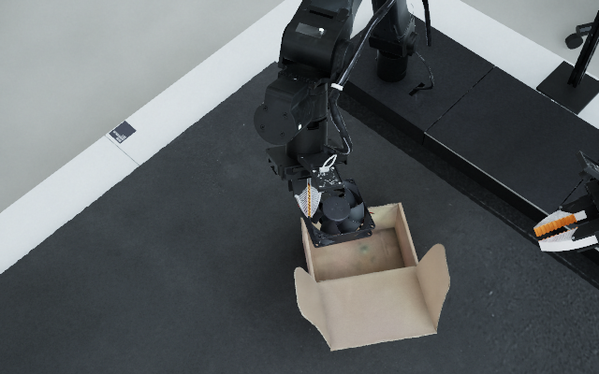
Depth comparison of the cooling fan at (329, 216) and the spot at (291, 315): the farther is the spot at (291, 315).
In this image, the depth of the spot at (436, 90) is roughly 1.36 m.
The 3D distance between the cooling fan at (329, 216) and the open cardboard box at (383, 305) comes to 0.18 m.
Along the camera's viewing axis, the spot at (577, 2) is 2.55 m out.
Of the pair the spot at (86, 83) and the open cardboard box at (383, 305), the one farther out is the spot at (86, 83).
